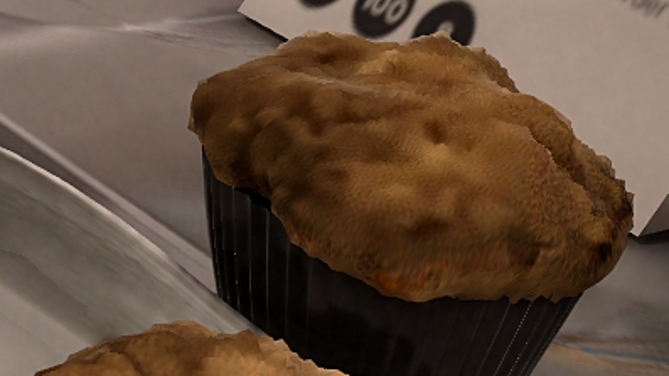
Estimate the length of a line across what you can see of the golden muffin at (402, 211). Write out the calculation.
True size: about 6.9 cm
Endpoints: (215, 72), (559, 328)
Apparent size = sqrt((559 - 215)^2 + (328 - 72)^2) = 429 px
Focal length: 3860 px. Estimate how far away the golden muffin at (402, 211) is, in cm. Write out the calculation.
Depth = focal length * true size / apparent size = 3860 * 6.9 / 429 = 62.1 cm
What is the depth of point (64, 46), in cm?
76.2
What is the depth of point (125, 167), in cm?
71.2
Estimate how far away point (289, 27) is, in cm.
78.1
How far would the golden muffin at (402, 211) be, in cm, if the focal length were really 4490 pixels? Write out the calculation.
Depth = focal length * true size / apparent size = 4490 * 6.9 / 429 = 72.2 cm
